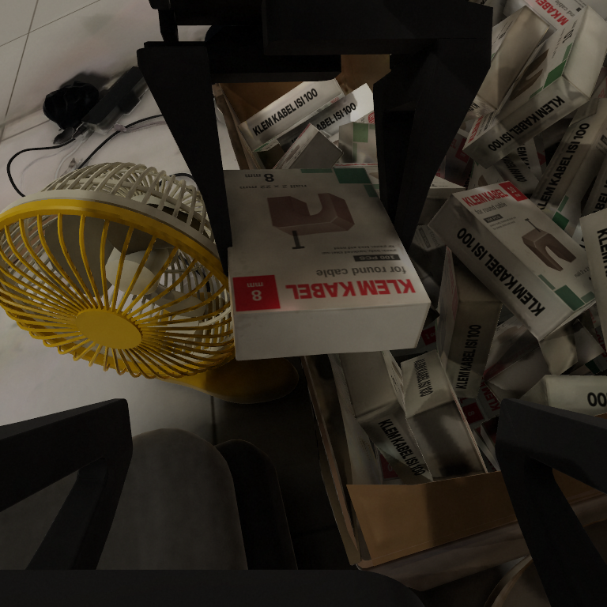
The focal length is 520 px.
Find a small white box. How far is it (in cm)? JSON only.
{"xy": [314, 286], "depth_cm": 17.1}
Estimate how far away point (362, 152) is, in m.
0.404
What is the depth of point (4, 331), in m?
0.697
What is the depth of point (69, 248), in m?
0.468
